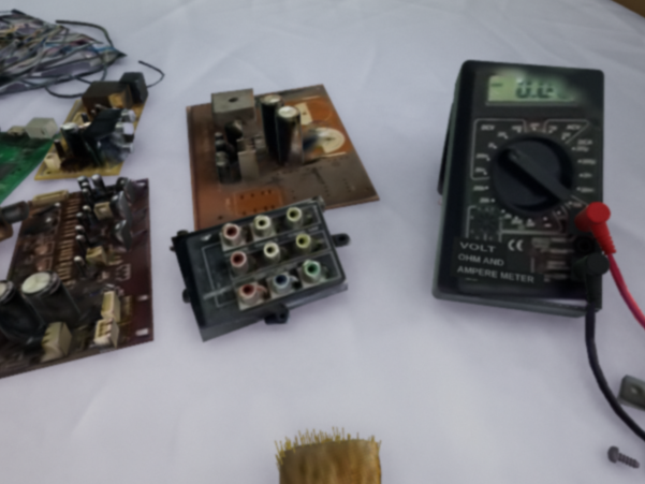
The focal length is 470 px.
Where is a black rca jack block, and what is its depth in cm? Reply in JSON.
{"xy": [293, 265], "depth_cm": 23.2}
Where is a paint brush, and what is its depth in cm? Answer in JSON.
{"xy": [345, 464], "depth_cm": 15.1}
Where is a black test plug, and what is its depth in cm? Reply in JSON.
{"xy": [596, 269], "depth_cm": 19.9}
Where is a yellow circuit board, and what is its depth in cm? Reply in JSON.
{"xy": [106, 121], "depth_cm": 32.7}
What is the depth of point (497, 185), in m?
0.230
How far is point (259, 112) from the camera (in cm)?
38.0
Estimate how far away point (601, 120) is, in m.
0.232
